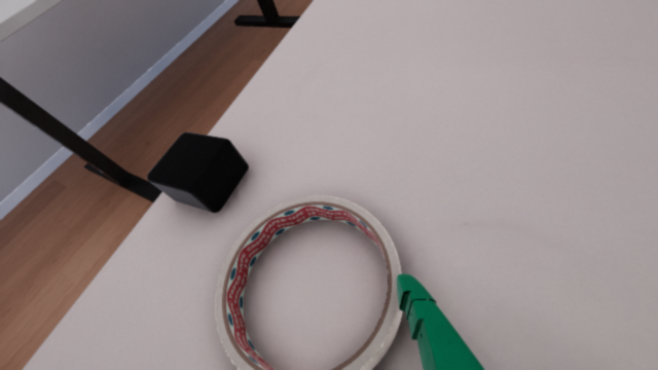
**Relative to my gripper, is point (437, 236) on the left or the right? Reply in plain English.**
Right for point (437, 236).

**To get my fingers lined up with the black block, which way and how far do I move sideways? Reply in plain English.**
8.6 cm left.

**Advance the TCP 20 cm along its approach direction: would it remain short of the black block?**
no

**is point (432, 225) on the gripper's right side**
yes

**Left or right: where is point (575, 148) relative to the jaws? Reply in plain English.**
The answer is right.

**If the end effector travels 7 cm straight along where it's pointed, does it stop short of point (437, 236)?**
no

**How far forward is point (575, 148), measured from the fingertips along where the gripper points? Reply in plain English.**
7.4 cm forward.

